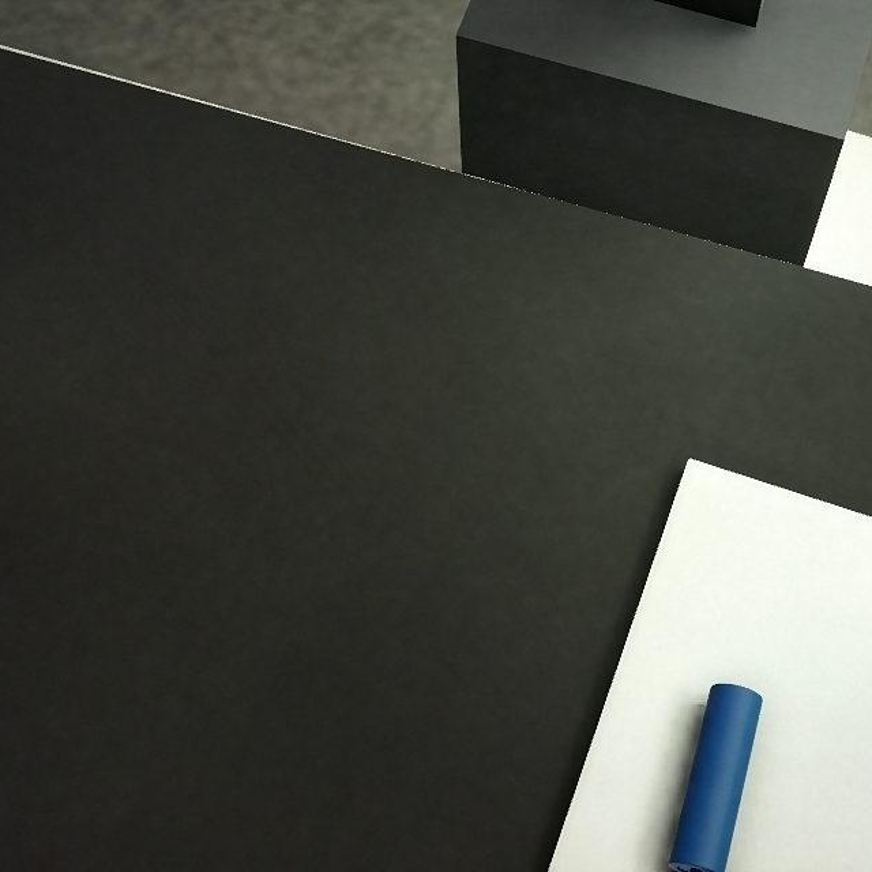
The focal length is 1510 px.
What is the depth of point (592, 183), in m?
0.58
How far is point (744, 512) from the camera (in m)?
0.45
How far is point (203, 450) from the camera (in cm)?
44.8
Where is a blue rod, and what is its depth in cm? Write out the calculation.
Location: (736, 733)
Edges: (689, 774), (743, 786)
Apparent size = sqrt((743 - 689)^2 + (786 - 774)^2) = 55 px
Physical size ≈ 1.5 cm
Distance = focal length * physical size / apparent size = 1510 * 1.5 / 55 = 41.2 cm
